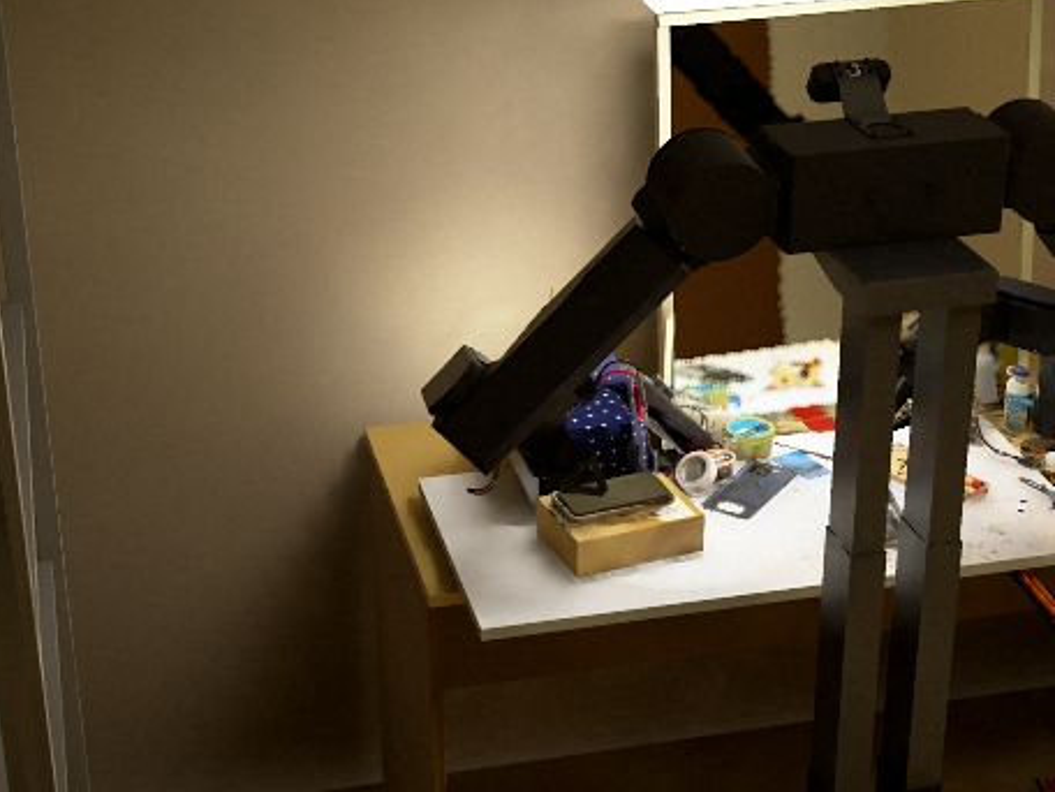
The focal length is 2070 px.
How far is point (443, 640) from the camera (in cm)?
284.5
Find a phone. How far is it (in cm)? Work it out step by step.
Position in the image: (593, 508)
Edge pixels: (558, 509), (666, 486)
Size in pixels = √((666 - 558)² + (509 - 486)²) = 110 px
Actual size ≈ 15.5 cm
Depth = focal length · actual size / size in pixels = 2070 · 15.5 / 110 = 291.7 cm
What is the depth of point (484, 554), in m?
2.823
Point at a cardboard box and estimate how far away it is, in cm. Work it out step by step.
Position in the image: (669, 533)
Edge pixels: (543, 540), (699, 509)
Size in pixels = √((699 - 543)² + (540 - 509)²) = 159 px
Actual size ≈ 21.7 cm
Depth = focal length · actual size / size in pixels = 2070 · 21.7 / 159 = 282.5 cm
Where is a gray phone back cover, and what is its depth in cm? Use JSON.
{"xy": [729, 492], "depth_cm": 296.8}
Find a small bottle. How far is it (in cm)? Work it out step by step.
Position in the image: (1021, 411)
Edge pixels: (1019, 378), (1019, 433)
Size in pixels = 433 - 378 = 55 px
Actual size ≈ 8.7 cm
Depth = focal length · actual size / size in pixels = 2070 · 8.7 / 55 = 327.4 cm
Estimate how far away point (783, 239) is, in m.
2.306
